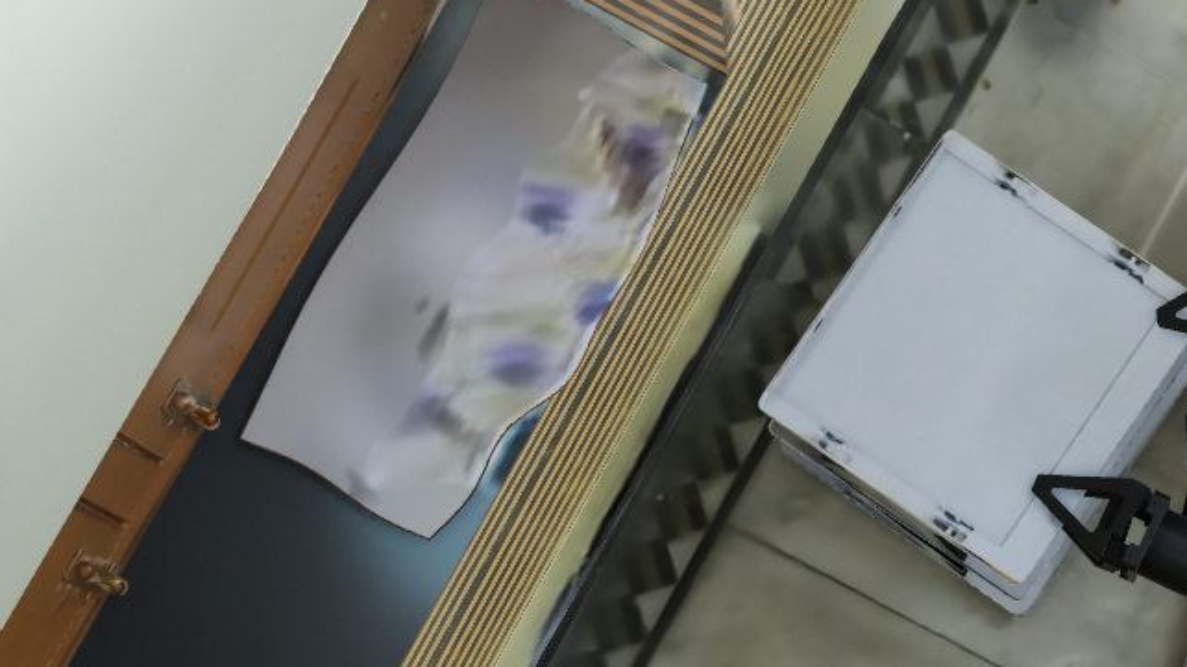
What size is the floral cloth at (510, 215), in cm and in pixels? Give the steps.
Real size ≈ 38.3 cm
Opposite edges: (347, 497), (617, 33)
Size in the image = √((617 − 347)² + (497 − 33)²) = 537 px
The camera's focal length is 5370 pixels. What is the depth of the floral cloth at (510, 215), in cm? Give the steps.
Depth = focal length × real size ÷ size in the image = 5370 × 38.3 ÷ 537 = 383.0 cm
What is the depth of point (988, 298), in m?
4.198
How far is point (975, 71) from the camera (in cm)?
458.1
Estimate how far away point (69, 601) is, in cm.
370.0
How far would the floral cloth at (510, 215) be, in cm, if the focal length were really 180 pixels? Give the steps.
Depth = focal length × real size ÷ size in the image = 180 × 38.3 ÷ 537 = 12.8 cm
